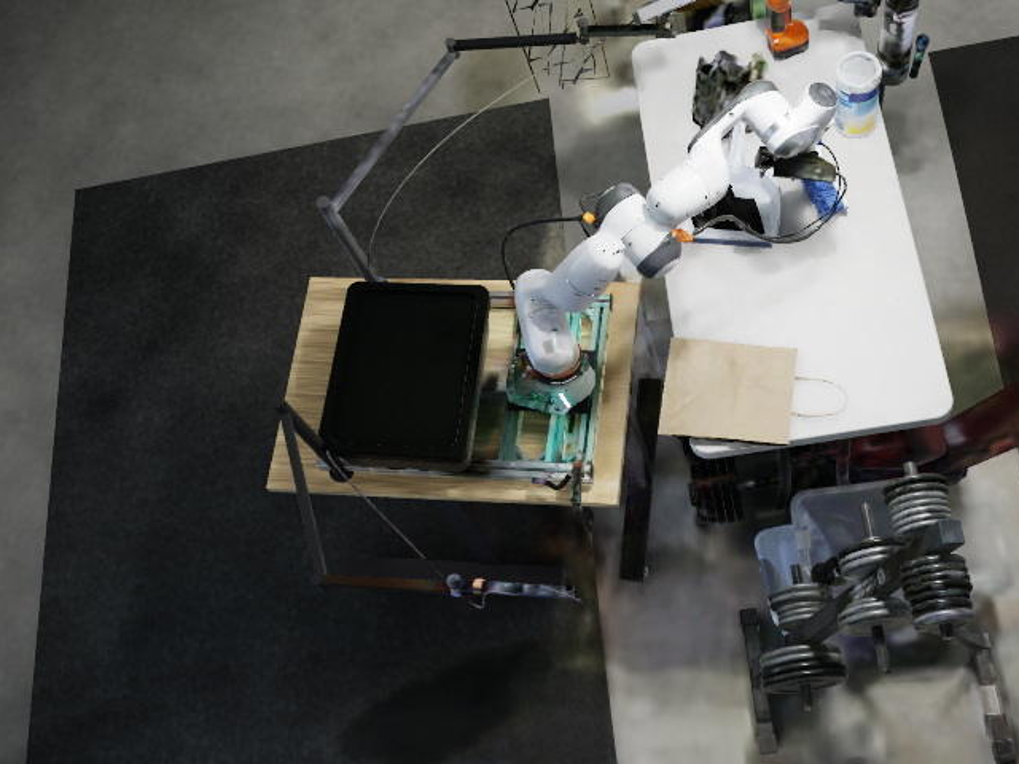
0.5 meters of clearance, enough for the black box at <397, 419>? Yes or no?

yes

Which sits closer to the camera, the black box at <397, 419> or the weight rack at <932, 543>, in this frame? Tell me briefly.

Should be the weight rack.

